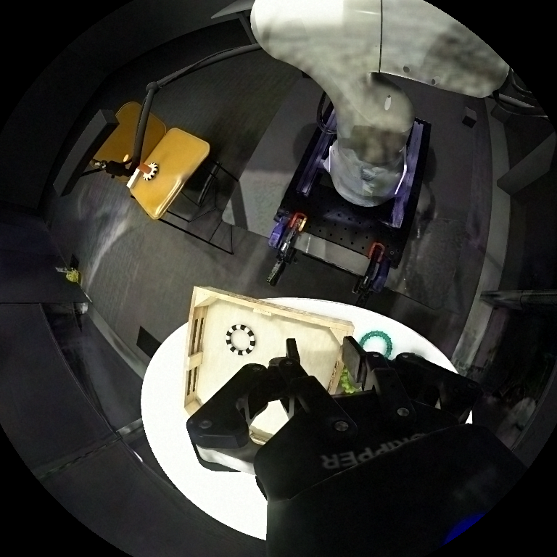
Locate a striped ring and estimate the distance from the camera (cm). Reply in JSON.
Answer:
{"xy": [244, 327], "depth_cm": 38.8}

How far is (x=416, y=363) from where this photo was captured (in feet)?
0.329

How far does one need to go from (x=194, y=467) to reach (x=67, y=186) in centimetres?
74.5

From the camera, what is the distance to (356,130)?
214 mm

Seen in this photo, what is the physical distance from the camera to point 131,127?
0.751 metres

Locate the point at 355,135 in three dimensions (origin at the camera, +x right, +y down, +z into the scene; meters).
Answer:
(0.100, -0.185, 0.226)

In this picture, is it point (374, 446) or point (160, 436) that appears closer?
point (374, 446)

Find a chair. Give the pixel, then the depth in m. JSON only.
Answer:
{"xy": [168, 179], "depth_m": 0.873}

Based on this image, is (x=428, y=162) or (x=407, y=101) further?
(x=428, y=162)

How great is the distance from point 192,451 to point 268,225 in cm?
64.4

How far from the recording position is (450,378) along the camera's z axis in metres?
0.078

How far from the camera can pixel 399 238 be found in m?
0.418

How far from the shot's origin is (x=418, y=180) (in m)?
0.407

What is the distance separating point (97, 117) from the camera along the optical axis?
163 millimetres

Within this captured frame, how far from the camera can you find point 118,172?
10.72 inches

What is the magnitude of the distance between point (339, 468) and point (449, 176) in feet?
2.080

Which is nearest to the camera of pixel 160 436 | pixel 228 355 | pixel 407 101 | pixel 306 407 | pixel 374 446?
pixel 374 446

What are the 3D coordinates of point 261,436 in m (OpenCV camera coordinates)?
(-0.036, 0.336, 0.373)

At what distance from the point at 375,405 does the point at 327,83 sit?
0.266 m
